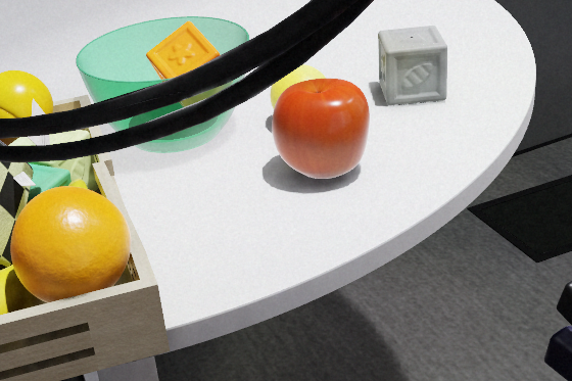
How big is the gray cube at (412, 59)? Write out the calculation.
Real size: about 7.2 cm
Edges: (411, 27), (414, 103)
Size in the image = sqrt((414 - 411)^2 + (103 - 27)^2) = 76 px
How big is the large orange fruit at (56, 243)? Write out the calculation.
Real size: about 7.0 cm
Edges: (11, 255), (128, 226)
Size in the image = sqrt((128 - 11)^2 + (255 - 226)^2) = 121 px
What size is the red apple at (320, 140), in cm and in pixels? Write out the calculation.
Real size: about 7.8 cm
Edges: (320, 78), (320, 178)
Size in the image = 178 - 78 = 100 px
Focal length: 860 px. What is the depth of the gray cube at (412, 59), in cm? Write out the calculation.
Depth = focal length * real size / size in the image = 860 * 7.2 / 76 = 81.5 cm
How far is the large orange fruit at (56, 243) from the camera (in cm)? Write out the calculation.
Depth = focal length * real size / size in the image = 860 * 7.0 / 121 = 49.8 cm
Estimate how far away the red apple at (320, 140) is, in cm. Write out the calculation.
Depth = focal length * real size / size in the image = 860 * 7.8 / 100 = 67.1 cm
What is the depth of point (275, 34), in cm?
16.8
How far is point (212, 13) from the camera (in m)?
1.067
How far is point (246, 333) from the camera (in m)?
1.666
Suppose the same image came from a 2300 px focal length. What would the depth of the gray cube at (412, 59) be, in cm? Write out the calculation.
Depth = focal length * real size / size in the image = 2300 * 7.2 / 76 = 217.9 cm
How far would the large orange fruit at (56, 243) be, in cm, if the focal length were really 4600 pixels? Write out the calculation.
Depth = focal length * real size / size in the image = 4600 * 7.0 / 121 = 266.1 cm
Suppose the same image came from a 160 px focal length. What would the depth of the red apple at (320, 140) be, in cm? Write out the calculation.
Depth = focal length * real size / size in the image = 160 * 7.8 / 100 = 12.5 cm
